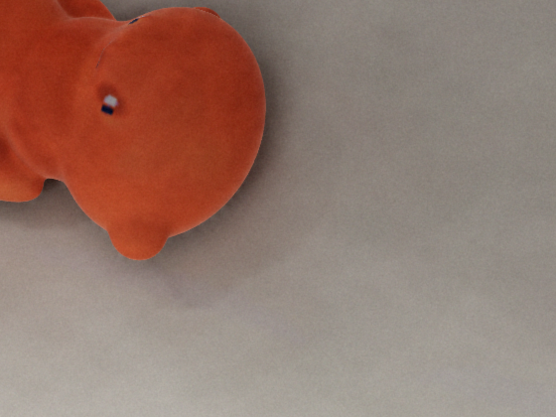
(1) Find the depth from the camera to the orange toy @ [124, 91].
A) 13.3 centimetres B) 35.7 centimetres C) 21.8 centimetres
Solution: B)
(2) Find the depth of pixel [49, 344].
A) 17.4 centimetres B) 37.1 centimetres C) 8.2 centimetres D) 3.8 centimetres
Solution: B)
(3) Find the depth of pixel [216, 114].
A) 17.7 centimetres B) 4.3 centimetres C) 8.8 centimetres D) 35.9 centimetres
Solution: D)
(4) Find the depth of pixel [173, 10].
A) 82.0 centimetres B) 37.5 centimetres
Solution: B)
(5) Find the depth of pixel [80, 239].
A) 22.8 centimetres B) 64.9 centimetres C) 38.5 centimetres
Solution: C)
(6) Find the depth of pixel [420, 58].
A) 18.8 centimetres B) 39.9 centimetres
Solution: B)
